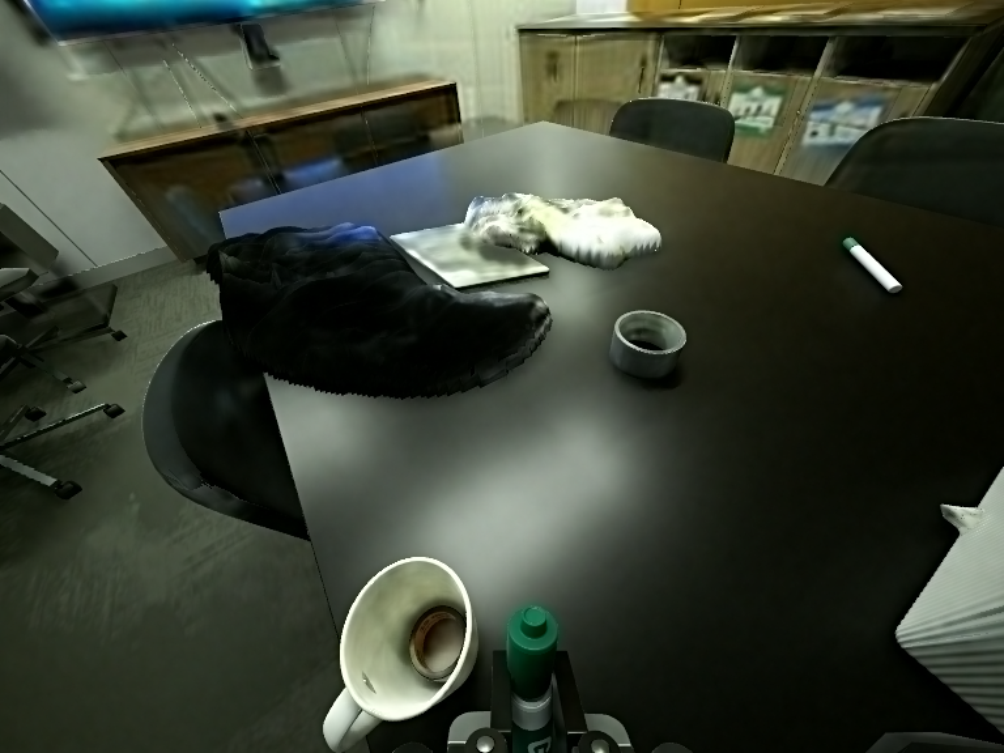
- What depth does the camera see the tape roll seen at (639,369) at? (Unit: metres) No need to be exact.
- 0.47 metres
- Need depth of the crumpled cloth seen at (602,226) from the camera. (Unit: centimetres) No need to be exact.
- 67 centimetres
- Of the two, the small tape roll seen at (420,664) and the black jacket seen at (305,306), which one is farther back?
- the black jacket
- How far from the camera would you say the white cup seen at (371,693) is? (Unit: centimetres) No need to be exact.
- 21 centimetres
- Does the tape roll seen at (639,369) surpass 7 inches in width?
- no
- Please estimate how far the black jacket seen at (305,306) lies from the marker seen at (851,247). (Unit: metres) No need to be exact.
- 0.95 metres
